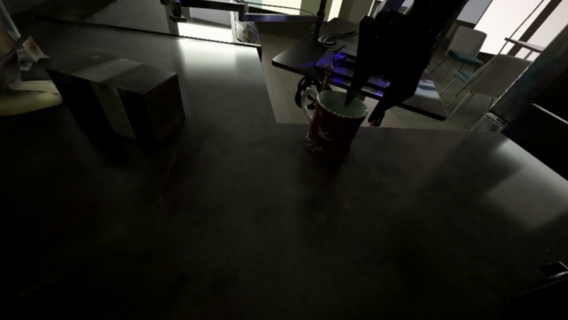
What is the direct line distance between point (528, 193) and the red mug at (334, 143) in inches?
Answer:
17.5
Give me the range from the camera to the small dark box at (129, 107). In inches, please.
Answer:
12.6
Could you figure out which of the red mug at (334, 143) and point (42, 54) is farther away?
Answer:
point (42, 54)
From the viewpoint of this shot, is point (370, 272) under 20 inches away? Write 1 for yes and 0 for no.
Answer:
1
Not the pixel distance, the real one: how far is the small dark box at (129, 107) from point (56, 297) in inches?
Answer:
9.0
Can you tell how far point (458, 293) is from the camera in inches?
Answer:
9.7
Could you tell me how far apart point (485, 221) and point (370, 272) really are in inches?
Answer:
10.2
Depth estimate for point (528, 193), please. In inches, please.
Answer:
16.2
